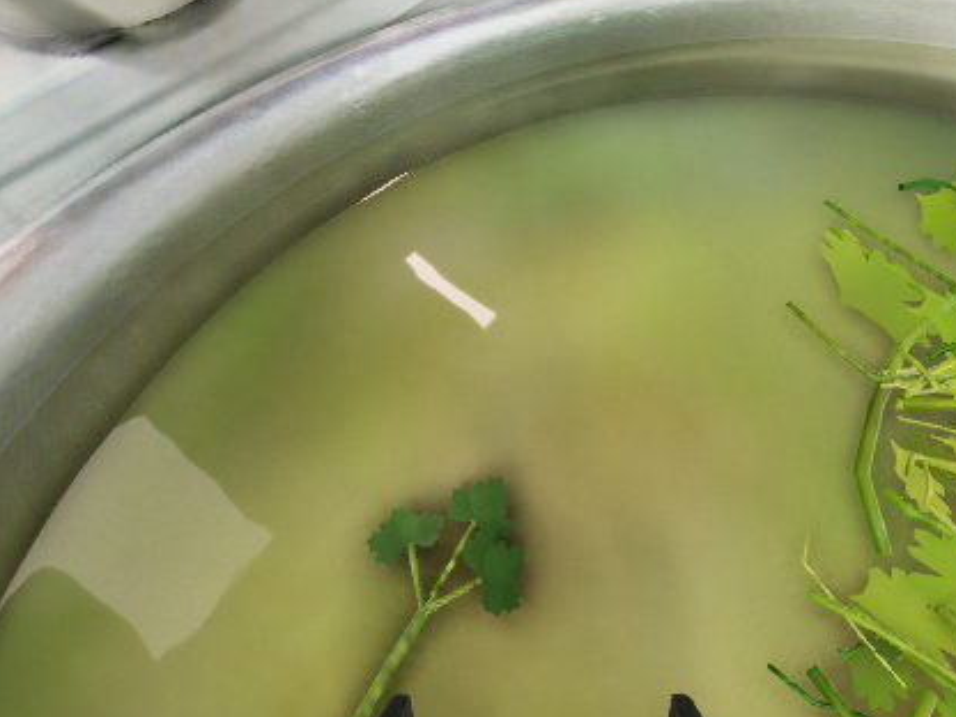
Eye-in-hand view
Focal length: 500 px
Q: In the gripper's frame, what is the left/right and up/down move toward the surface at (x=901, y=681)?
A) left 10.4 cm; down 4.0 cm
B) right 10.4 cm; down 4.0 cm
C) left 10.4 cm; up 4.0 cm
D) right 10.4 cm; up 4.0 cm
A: B
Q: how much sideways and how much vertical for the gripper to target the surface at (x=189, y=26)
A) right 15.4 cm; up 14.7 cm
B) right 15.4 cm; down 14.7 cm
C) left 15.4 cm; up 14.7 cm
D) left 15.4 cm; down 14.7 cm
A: C
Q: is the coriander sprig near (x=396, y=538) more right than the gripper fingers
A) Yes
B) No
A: B
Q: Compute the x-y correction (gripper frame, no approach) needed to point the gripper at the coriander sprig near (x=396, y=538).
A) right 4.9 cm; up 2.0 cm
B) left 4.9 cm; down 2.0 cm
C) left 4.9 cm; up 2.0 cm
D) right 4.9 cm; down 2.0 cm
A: B
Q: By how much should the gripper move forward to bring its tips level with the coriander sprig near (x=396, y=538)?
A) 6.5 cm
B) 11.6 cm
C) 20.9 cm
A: A
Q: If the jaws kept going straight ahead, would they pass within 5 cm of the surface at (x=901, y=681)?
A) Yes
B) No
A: B
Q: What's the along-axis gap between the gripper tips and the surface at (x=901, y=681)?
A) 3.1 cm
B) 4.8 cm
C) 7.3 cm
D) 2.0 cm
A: A
